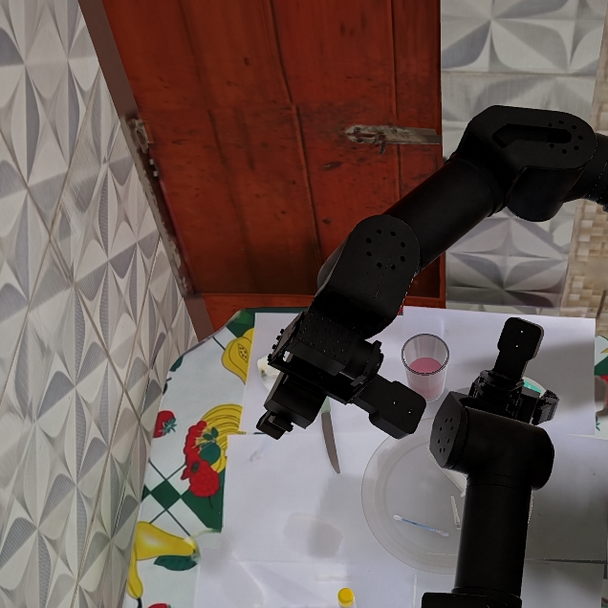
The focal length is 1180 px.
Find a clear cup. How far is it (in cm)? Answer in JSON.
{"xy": [418, 355], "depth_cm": 173.1}
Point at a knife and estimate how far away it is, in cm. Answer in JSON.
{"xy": [329, 430], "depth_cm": 173.6}
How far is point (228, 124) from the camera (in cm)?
163.6
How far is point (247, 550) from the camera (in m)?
1.654
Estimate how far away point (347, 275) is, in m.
1.159
